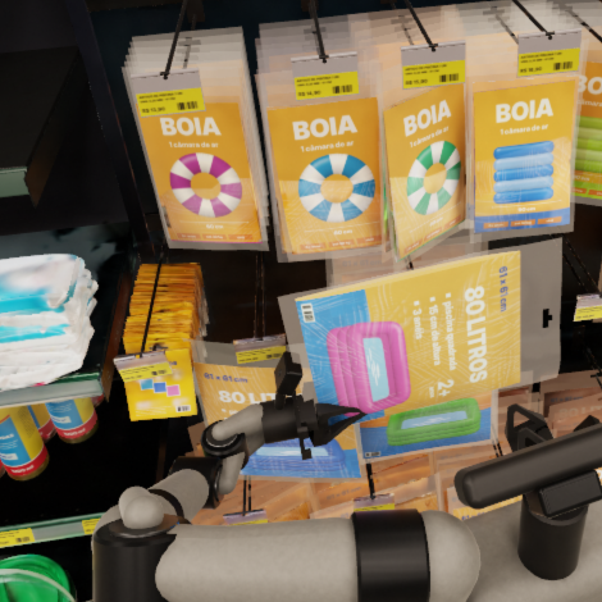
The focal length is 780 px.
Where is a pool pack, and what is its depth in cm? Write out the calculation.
Location: (454, 346)
Endpoints: (301, 364), (560, 305)
Size in pixels = √((560 - 301)² + (364 - 305)²) = 266 px
Actual size ≈ 34.7 cm
Depth = focal length · actual size / size in pixels = 780 · 34.7 / 266 = 101.8 cm
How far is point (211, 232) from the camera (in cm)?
122.0
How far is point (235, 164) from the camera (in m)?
1.14
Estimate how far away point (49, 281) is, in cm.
114.4
